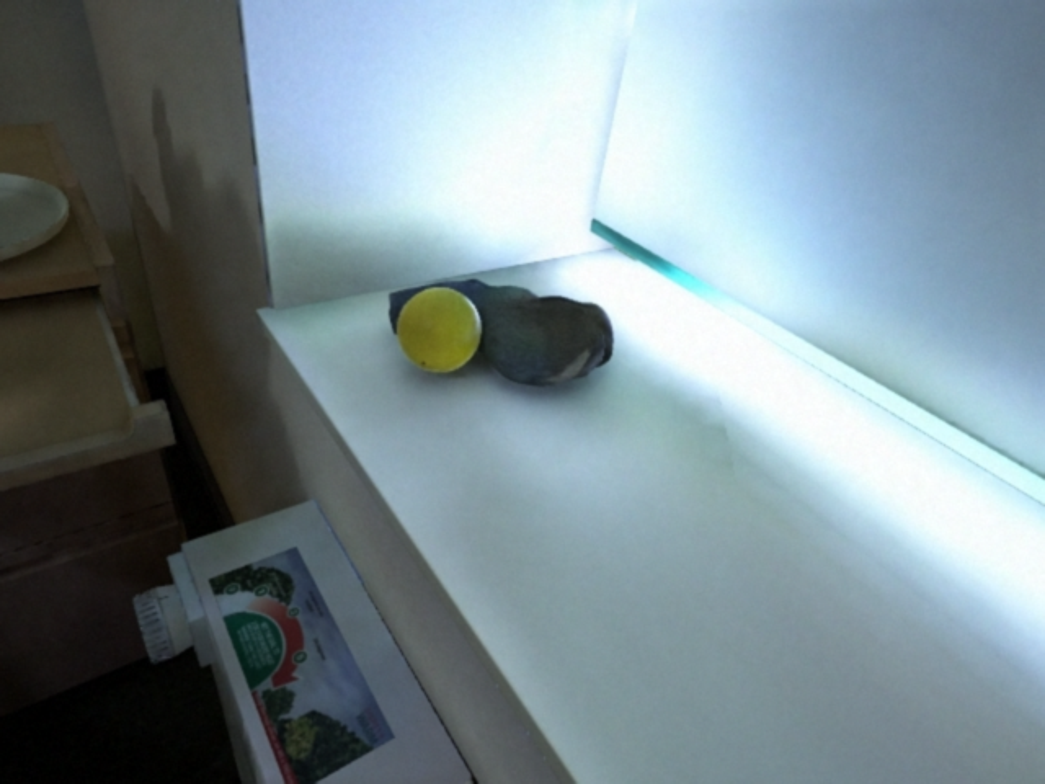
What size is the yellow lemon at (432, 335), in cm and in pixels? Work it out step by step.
Real size ≈ 6.7 cm
Endpoints: (409, 359), (468, 300)
Size in pixels = √((468 - 409)² + (359 - 300)²) = 83 px
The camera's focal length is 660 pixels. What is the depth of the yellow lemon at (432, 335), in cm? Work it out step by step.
Distance from the camera = focal length × real size / size in pixels = 660 × 6.7 / 83 = 53.3 cm
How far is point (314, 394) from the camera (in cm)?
51.2
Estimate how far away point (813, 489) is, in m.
0.494
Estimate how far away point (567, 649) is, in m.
0.359
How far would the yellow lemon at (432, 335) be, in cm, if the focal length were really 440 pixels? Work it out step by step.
Distance from the camera = focal length × real size / size in pixels = 440 × 6.7 / 83 = 35.5 cm
